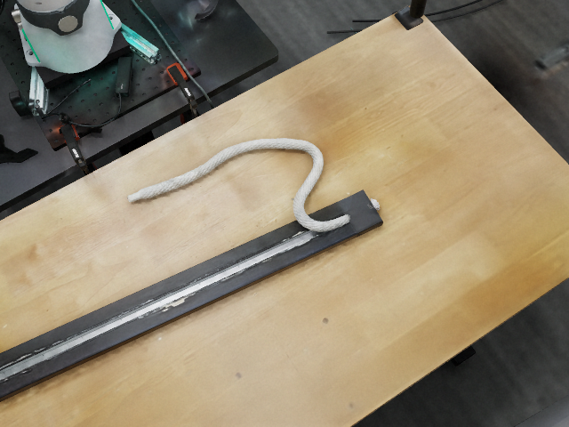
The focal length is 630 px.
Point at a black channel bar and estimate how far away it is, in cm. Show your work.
Pixel: (120, 329)
Edge pixels: (176, 274), (193, 312)
Span in the image = √((193 - 176)² + (312 - 274)²) = 42 px
True span ≈ 6.9 cm
Depth = focal length × true span / span in the image = 630 × 6.9 / 42 = 103.5 cm
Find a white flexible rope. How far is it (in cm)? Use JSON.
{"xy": [315, 177], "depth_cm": 108.4}
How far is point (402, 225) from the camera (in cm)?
106.1
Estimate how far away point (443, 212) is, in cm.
107.0
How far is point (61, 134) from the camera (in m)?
1.129
